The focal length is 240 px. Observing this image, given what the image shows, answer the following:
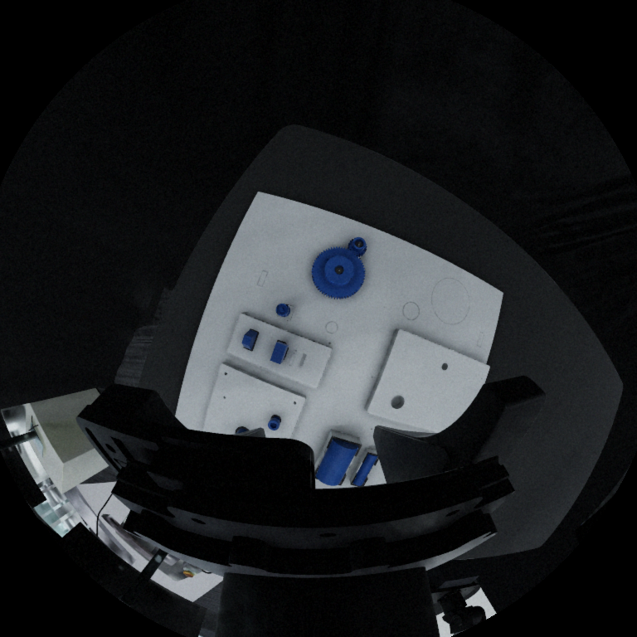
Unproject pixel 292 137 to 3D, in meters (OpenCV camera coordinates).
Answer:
(-0.041, -0.287, 0.299)

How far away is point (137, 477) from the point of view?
0.03m

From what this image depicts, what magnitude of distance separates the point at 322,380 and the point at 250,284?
14.4 cm

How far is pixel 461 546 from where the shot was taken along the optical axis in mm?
23

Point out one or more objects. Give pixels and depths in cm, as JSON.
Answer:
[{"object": "blue gear", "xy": [346, 282], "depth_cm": 26.0}, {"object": "large blue cylinder", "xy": [335, 469], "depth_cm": 23.6}]

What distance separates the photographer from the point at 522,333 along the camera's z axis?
0.28 meters

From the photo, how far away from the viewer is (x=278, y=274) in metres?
0.28

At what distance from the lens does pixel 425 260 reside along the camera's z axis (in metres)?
0.28

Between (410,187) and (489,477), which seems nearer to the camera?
(489,477)

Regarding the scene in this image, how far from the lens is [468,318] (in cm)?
27.7

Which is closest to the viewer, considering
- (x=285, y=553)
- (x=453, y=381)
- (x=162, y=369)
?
(x=285, y=553)

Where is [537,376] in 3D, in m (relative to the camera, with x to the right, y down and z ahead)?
(0.379, 0.101, 0.279)

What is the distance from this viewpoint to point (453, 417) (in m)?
0.26

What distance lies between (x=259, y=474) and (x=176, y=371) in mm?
317

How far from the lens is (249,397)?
265 mm

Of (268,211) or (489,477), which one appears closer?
(489,477)

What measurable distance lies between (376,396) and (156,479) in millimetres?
257
